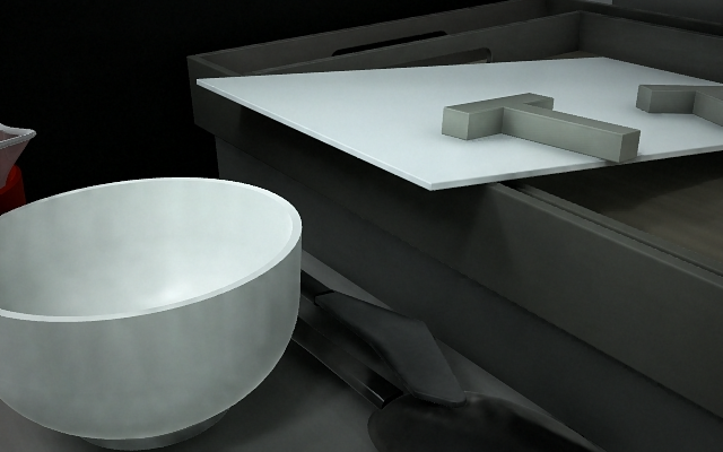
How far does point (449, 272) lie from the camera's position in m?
0.407

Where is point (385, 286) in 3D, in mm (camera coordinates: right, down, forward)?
(11, 28, 456)

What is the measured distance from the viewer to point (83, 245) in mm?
420

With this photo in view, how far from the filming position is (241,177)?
1.876ft

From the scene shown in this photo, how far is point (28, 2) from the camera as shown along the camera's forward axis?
56.2cm

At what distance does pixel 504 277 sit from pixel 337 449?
8.9 centimetres

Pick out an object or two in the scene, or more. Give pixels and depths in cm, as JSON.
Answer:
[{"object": "white bowl", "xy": [107, 331], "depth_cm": 30.7}, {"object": "black turner", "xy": [406, 351], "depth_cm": 38.5}]

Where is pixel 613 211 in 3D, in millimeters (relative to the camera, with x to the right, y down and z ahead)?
(108, -6, 421)

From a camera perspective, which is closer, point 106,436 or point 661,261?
point 661,261

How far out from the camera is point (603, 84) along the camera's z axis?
1.850 ft

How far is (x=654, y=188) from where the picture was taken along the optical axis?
0.444 m

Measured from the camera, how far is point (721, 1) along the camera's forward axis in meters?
0.619

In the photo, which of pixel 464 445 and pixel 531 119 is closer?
pixel 464 445

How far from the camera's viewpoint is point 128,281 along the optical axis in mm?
429

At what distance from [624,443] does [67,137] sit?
39.7 centimetres

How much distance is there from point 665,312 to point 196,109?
369 millimetres

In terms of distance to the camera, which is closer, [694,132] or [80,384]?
[80,384]

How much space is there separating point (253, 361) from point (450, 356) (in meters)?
0.106
